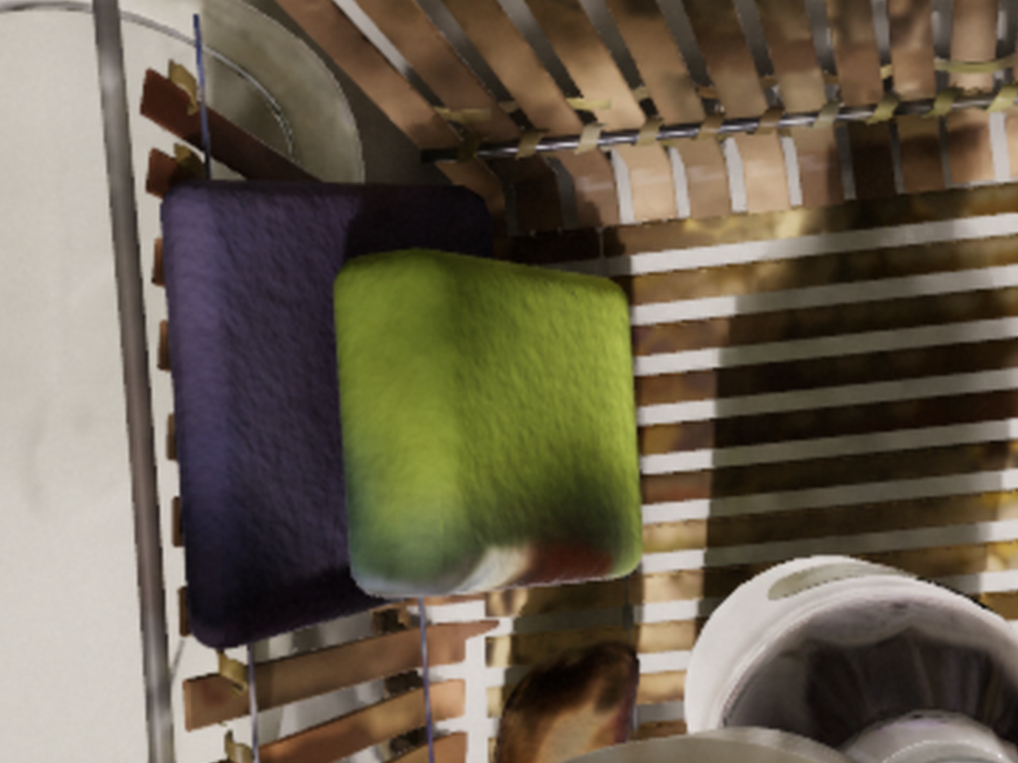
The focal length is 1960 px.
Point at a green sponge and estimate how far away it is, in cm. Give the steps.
Position in the image: (450, 424)
Opposite edges: (478, 258), (498, 589)
Span in pixels = √((498 − 478)² + (589 − 258)²) = 332 px
True span ≈ 6.6 cm
Depth = focal length × true span ÷ span in pixels = 1960 × 6.6 ÷ 332 = 39.0 cm
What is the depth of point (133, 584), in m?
0.445
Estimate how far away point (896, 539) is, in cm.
46.0
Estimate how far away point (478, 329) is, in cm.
38.5
